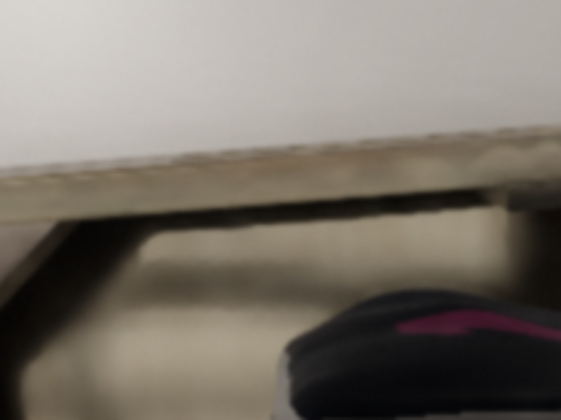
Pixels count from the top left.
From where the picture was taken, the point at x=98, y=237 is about 0.301 m away.
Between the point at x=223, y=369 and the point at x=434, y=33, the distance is 0.091 m.
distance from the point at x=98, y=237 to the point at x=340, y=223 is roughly 0.055 m
